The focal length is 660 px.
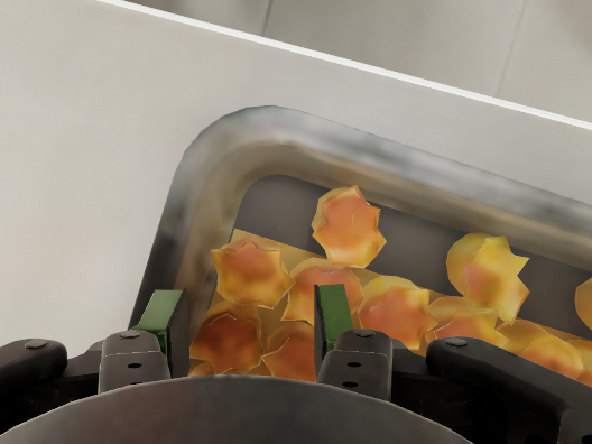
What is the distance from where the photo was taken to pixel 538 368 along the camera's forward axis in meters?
0.12

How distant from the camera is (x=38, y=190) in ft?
0.95

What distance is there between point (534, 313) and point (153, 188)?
0.18 metres

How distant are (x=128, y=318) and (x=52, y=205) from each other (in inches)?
2.46

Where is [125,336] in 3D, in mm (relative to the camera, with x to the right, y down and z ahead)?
(-36, 24, 138)

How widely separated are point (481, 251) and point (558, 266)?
0.06 meters

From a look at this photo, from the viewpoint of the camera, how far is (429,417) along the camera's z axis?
0.14 m

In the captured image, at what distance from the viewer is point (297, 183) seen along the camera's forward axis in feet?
0.96

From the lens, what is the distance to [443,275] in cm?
30.3

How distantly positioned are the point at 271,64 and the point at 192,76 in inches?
1.40

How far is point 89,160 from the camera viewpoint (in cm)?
28.9

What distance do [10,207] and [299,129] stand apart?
0.473ft

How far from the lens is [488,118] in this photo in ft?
0.97

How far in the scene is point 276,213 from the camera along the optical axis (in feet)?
0.97

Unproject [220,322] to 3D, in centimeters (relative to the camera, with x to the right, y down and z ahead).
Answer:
(-3.1, 4.1, 26.9)

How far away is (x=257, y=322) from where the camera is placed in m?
0.27

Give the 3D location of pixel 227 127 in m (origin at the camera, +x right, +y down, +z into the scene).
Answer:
(-0.025, -0.034, 0.235)
